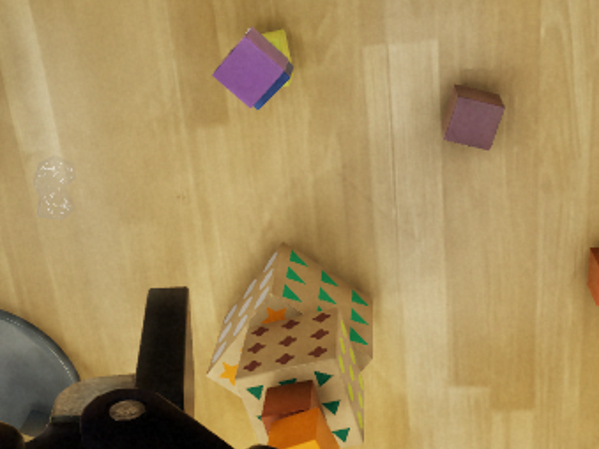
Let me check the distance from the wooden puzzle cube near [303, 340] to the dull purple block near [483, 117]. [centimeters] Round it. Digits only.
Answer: 15
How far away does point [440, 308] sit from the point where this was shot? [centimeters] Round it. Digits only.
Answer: 56
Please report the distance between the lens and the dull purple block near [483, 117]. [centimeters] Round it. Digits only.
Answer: 49
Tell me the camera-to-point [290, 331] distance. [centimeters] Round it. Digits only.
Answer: 48
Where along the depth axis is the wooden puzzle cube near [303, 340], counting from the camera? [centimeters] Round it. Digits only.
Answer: 47
